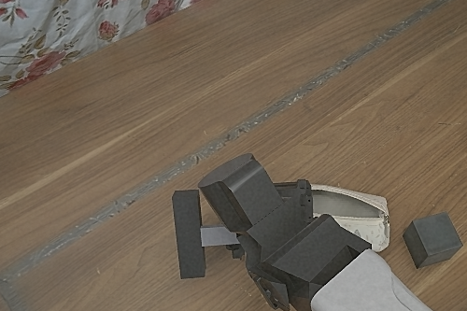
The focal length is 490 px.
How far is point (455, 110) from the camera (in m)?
0.827
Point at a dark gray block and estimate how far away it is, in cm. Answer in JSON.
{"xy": [431, 232], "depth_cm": 65.5}
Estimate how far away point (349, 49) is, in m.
0.871
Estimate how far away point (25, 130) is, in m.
0.731
